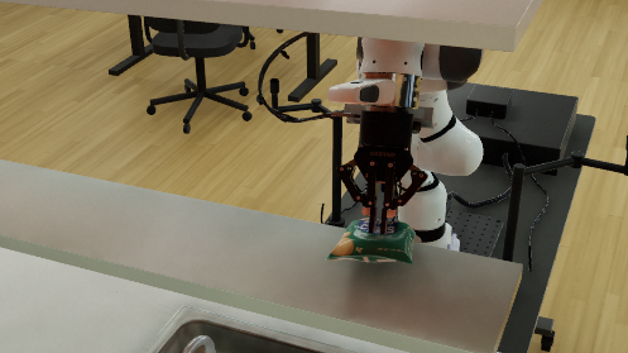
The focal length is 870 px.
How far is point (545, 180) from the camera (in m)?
2.487
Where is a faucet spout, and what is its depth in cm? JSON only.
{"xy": [192, 344], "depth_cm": 157.0}
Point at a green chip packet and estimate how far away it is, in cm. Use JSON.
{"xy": [398, 243], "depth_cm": 121.9}
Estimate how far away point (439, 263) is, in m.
1.277
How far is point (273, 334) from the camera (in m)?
1.956
